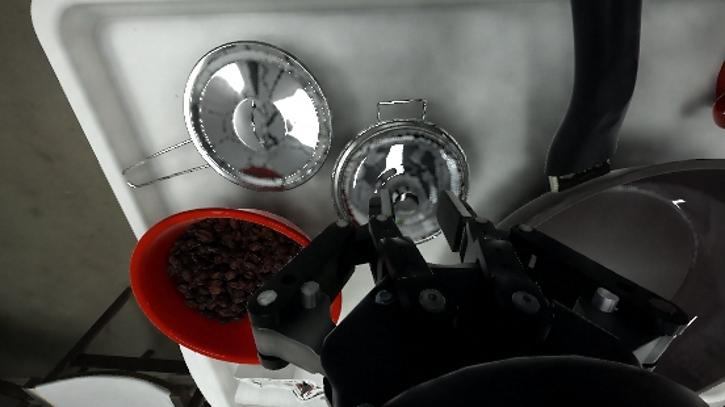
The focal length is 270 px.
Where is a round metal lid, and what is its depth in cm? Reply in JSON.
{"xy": [263, 95], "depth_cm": 17.3}
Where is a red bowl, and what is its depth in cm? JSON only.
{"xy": [151, 282], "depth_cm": 21.4}
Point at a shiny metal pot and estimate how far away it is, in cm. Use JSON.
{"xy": [340, 158], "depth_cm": 18.4}
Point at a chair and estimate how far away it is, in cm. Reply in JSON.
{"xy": [130, 389], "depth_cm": 90.2}
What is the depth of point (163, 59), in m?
0.188
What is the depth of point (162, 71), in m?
0.191
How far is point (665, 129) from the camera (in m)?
0.214
